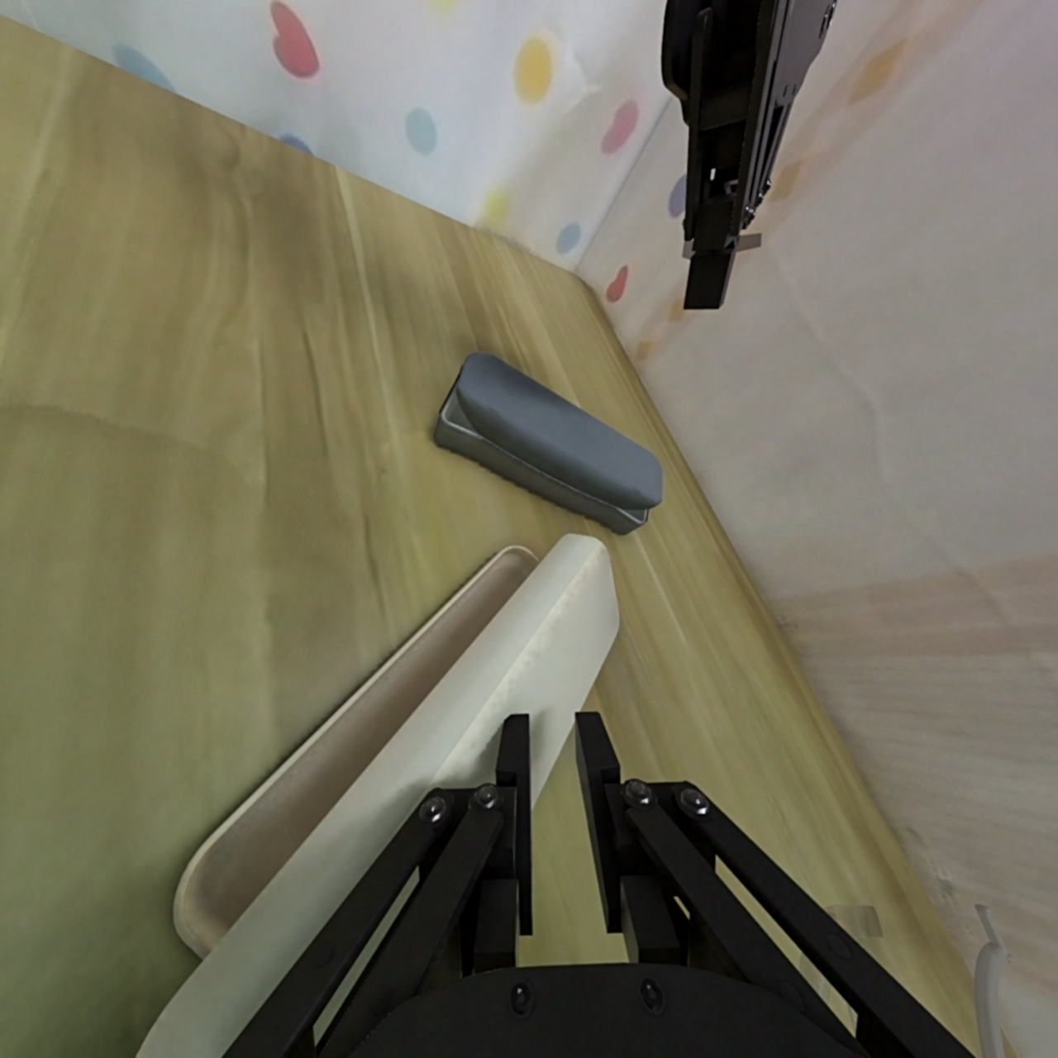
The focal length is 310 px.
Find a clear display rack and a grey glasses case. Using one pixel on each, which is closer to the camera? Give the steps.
Clear display rack: pixel (985, 993), depth ≈ 14.5 cm
Grey glasses case: pixel (484, 416), depth ≈ 17.4 cm
Depths: 14.5 < 17.4
Answer: clear display rack
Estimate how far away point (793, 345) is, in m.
0.27
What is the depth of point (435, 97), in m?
0.30
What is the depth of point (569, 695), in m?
0.12
